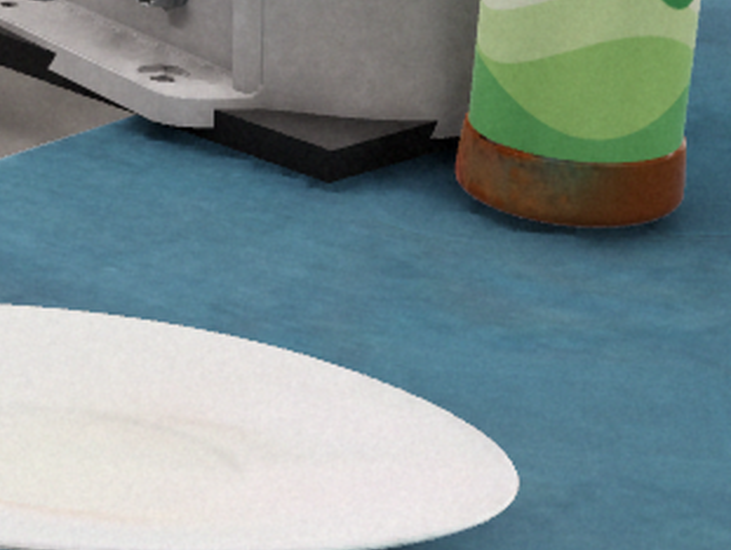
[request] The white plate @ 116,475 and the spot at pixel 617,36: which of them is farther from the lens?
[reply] I think the spot at pixel 617,36.
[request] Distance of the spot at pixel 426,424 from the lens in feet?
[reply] About 3.9 feet.
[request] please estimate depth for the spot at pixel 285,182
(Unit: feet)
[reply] The spot at pixel 285,182 sits about 4.6 feet away.
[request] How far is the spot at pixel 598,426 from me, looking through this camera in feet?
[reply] 4.0 feet.
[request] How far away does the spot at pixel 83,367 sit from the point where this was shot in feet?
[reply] The depth is 4.0 feet.
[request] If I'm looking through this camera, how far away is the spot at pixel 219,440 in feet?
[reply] 3.9 feet, roughly.
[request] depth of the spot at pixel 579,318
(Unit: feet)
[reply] Approximately 4.3 feet.
